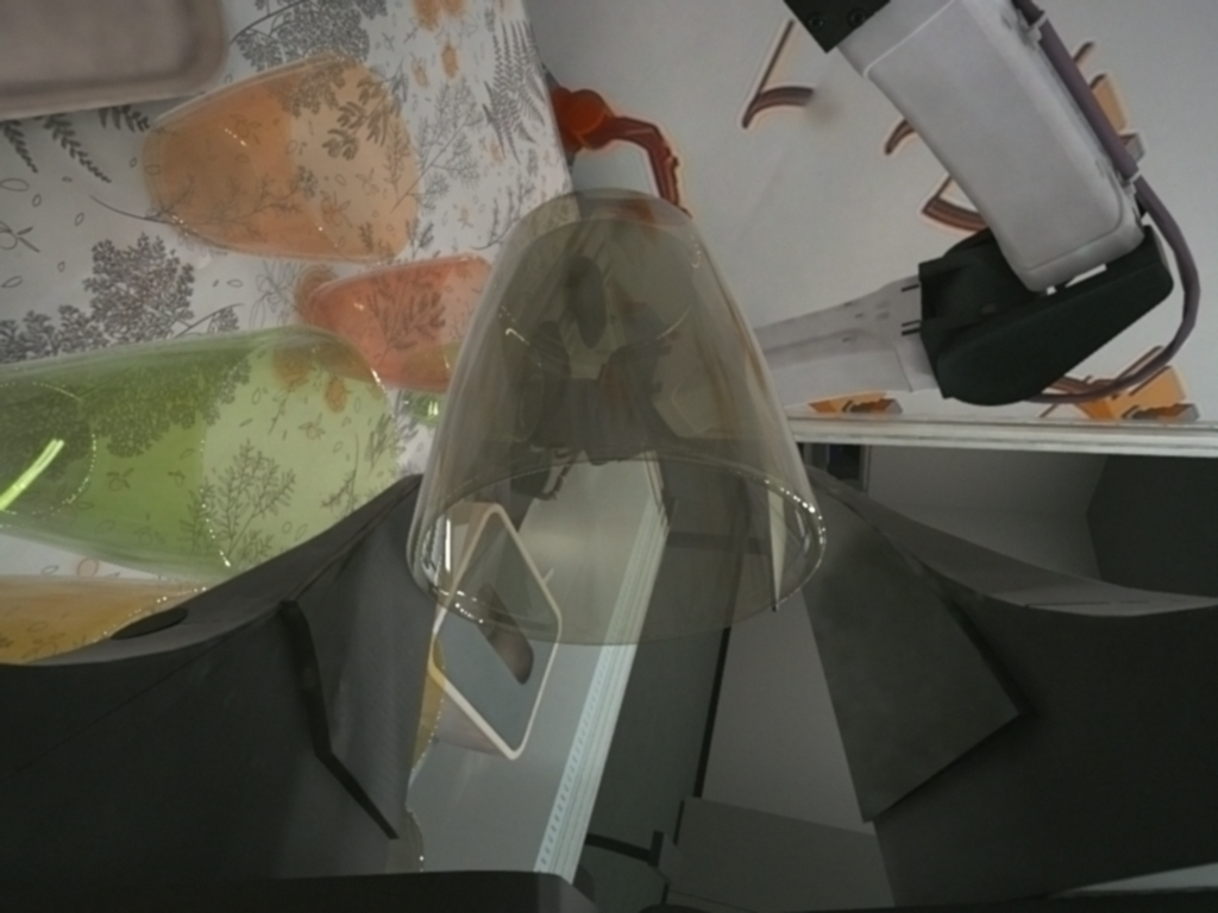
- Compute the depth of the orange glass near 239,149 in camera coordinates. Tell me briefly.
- Roughly 271 mm.
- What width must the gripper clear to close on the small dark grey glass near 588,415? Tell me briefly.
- About 63 mm, judging by the image.
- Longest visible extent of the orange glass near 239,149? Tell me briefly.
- Maybe 114 mm.
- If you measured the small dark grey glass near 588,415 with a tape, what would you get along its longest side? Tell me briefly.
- Somewhere around 94 mm.
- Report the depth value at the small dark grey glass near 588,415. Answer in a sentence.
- It's about 102 mm away.
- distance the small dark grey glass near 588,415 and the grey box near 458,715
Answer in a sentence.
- I get 417 mm.
